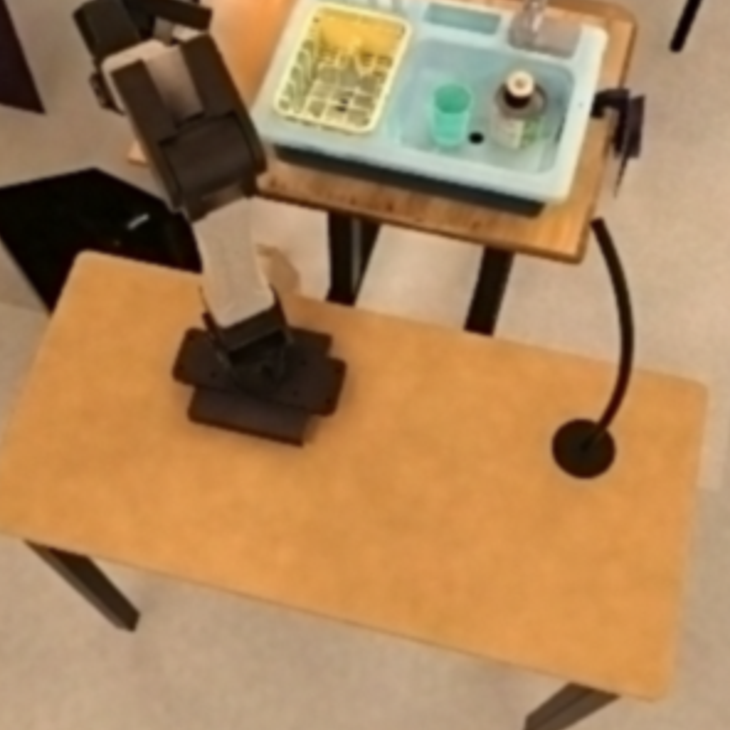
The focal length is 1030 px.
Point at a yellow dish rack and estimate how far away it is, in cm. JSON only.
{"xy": [346, 20], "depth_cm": 132.2}
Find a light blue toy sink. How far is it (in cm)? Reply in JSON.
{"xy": [492, 45], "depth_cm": 128.6}
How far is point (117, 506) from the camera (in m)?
1.19
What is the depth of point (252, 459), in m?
1.21
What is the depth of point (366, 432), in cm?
121.2
